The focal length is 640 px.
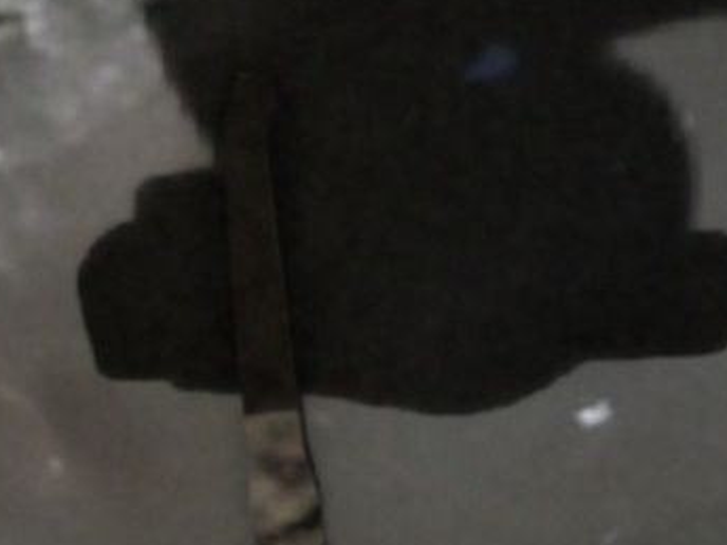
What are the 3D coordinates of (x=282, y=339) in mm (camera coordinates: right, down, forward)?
(-24, 19, 186)

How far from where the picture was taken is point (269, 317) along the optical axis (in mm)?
181

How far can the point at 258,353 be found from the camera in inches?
7.29

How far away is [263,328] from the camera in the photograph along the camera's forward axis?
7.17 inches

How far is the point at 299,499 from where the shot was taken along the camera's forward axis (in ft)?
0.704

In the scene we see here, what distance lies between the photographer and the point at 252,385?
189mm

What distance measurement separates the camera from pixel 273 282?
7.00 inches

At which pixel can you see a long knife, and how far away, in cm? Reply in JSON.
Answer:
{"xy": [275, 478], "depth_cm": 20.9}

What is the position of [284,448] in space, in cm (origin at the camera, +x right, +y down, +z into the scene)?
(-2.6, 5.7, 20.3)

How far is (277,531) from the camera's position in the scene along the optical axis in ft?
0.720

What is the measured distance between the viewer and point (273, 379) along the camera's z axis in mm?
191
